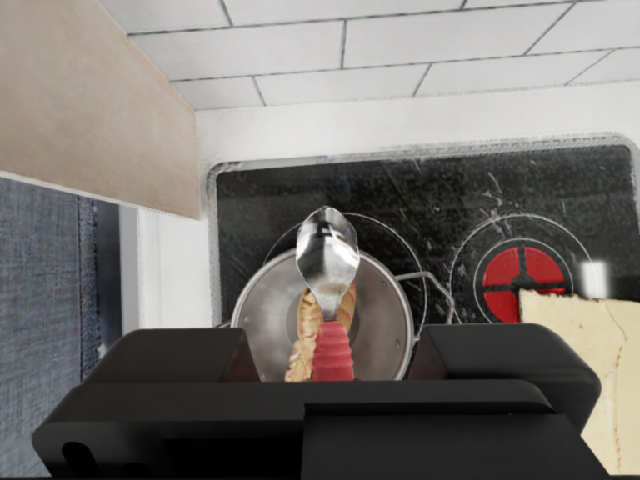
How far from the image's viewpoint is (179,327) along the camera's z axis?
8.12 inches

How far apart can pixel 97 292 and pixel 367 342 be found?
0.243m

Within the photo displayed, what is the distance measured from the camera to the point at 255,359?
185 millimetres

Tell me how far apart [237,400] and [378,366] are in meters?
0.164

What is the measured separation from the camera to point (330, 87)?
193 millimetres

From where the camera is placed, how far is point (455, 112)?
0.209 meters

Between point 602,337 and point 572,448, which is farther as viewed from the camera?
point 602,337

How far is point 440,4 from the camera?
133 mm

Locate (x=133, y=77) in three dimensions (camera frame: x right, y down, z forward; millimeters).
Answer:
(-83, -72, 141)

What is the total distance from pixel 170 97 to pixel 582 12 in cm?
20.4

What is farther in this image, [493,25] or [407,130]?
[407,130]

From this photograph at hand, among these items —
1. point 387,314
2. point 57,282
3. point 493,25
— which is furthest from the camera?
point 57,282

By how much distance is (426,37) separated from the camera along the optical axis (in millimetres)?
153

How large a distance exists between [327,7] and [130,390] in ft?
0.488

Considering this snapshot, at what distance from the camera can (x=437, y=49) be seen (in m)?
0.163

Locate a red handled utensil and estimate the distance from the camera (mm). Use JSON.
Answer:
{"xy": [327, 276], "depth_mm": 160}

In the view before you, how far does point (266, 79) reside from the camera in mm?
180

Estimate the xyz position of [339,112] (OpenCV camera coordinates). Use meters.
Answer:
(0.013, -0.084, 0.210)
